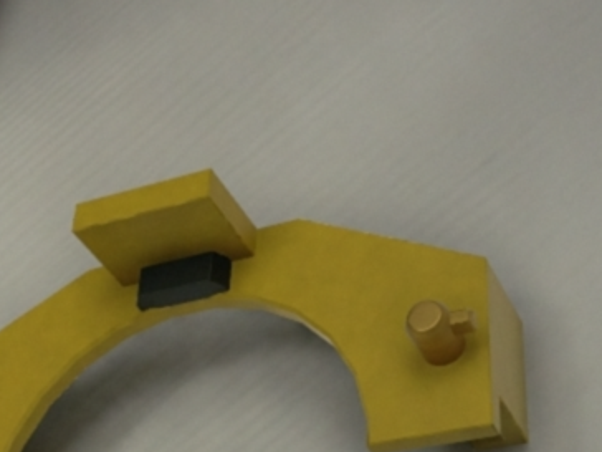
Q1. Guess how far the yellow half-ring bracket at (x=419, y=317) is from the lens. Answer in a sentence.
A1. It's about 23.5 cm away.

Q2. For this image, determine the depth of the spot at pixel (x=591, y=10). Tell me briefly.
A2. About 30.5 cm from the camera.

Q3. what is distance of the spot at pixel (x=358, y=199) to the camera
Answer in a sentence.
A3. The depth is 30.1 cm.

